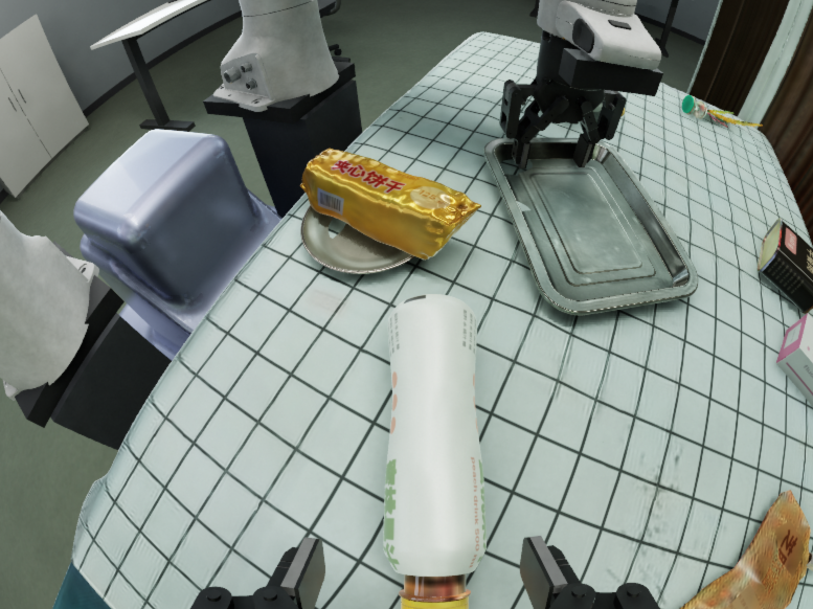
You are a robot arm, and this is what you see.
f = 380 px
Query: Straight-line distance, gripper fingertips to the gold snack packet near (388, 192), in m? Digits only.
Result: 0.260
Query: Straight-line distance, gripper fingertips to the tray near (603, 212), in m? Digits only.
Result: 0.368
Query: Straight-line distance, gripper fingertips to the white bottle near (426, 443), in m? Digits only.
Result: 0.067
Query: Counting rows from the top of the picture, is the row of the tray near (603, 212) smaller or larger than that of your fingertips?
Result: smaller
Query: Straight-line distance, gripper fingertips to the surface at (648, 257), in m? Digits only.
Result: 0.343
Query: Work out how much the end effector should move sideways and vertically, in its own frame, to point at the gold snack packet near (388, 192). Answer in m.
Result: left by 0.026, then up by 0.203
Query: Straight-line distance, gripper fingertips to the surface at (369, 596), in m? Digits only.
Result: 0.106
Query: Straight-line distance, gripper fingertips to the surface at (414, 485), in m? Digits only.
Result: 0.048
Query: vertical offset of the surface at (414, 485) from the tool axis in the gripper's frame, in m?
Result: up by 0.012
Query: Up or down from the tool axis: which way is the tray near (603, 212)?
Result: up
